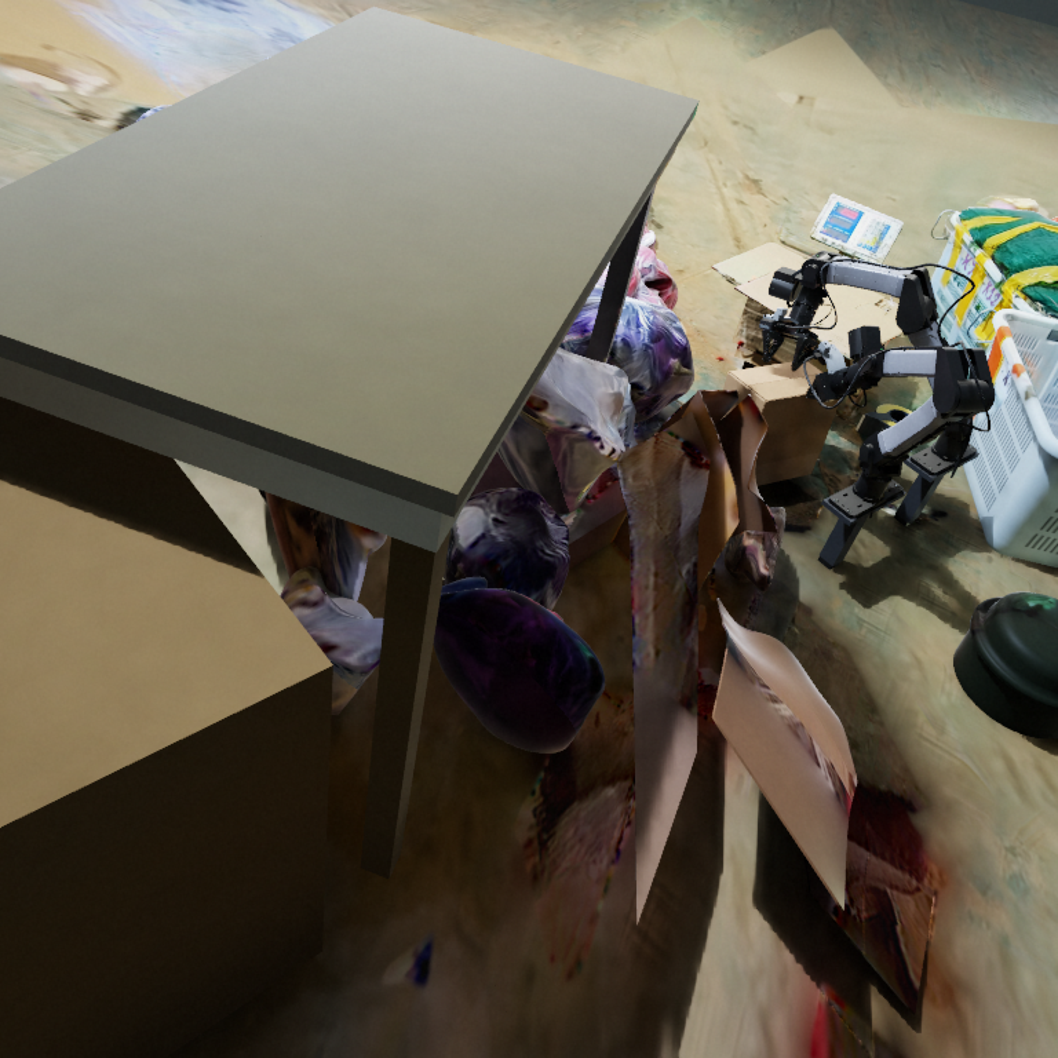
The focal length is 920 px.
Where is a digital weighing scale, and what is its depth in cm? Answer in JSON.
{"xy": [841, 232], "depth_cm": 280.7}
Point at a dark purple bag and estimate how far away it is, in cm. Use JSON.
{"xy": [525, 661], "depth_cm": 147.6}
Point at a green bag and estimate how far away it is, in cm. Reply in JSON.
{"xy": [1033, 233], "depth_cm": 271.7}
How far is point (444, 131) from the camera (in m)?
1.514
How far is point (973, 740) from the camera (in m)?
1.898
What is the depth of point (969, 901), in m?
1.631
